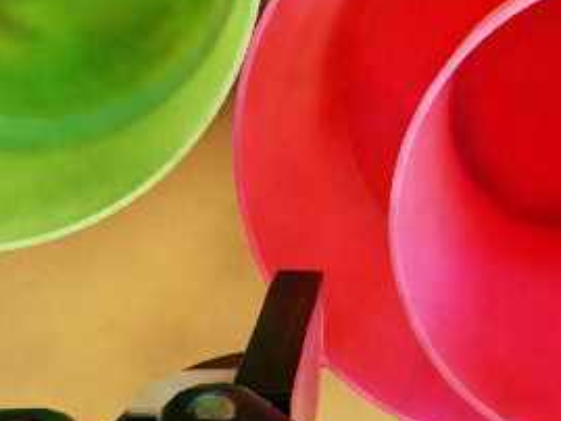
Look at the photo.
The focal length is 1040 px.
Depth of pixel (26, 3) from the viewer?
The distance between the lens and pixel (26, 3) is 231 millimeters.

Am I right that pixel (82, 13) is closer to the camera than pixel (267, 334), or not? Answer yes or no.
no

how far away is pixel (197, 399) from the camera in this shot
From the lens, pixel (197, 399) is about 116 millimeters away.

Tell me how far into the scene pixel (407, 230) sits, measured from the camera.
Relative to the camera, pixel (407, 230) sits at a depth of 163 millimeters.

